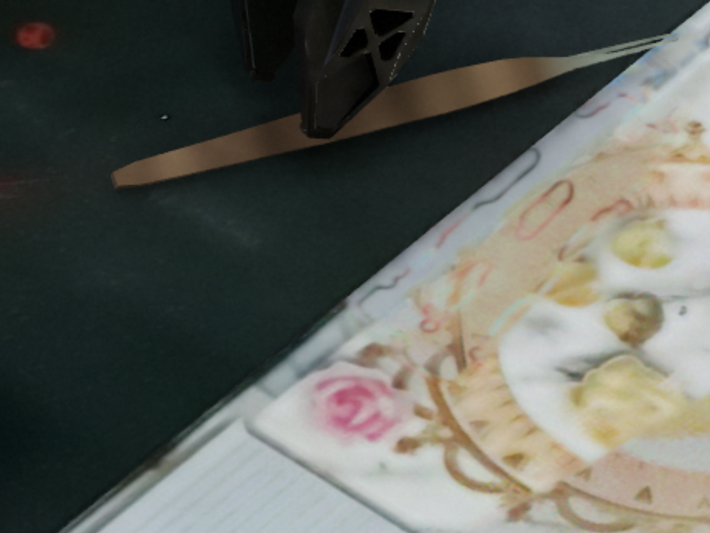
[request] What is the distance between the brown tweezers at x=408, y=110 and the spot at x=10, y=262, measured point to point in cm? Answer in a sentence.
[reply] The vector from the brown tweezers at x=408, y=110 to the spot at x=10, y=262 has a length of 10.0 cm.
[request] What depth does the camera see the spot at x=356, y=185 at in cm? Answer in a sentence.
[reply] The spot at x=356, y=185 is at a depth of 103.2 cm.
[request] What distance separates the spot at x=319, y=79 from the camera in cm? Answer in a sentence.
[reply] The picture puts the spot at x=319, y=79 at a depth of 100.7 cm.
[request] In the actual world, the spot at x=247, y=231 is how far from the spot at x=314, y=142 in cm? Answer in a sentence.
[reply] The spot at x=247, y=231 and the spot at x=314, y=142 are 3.2 cm apart.
[request] Give an estimate of the distance between the spot at x=356, y=185 and the spot at x=319, y=79. Answer in cm. Answer in a sentence.
[reply] The estimated distance from the spot at x=319, y=79 to the spot at x=356, y=185 is 3.4 cm.
[request] I'm checking: the brown tweezers at x=408, y=110 further than 200 cm from the camera? Answer yes or no.
[reply] no
[request] how far apart the spot at x=154, y=362 and the spot at x=415, y=76
Answer in cm. Answer in a sentence.
[reply] The 3D distance between the spot at x=154, y=362 and the spot at x=415, y=76 comes to 11.1 cm.
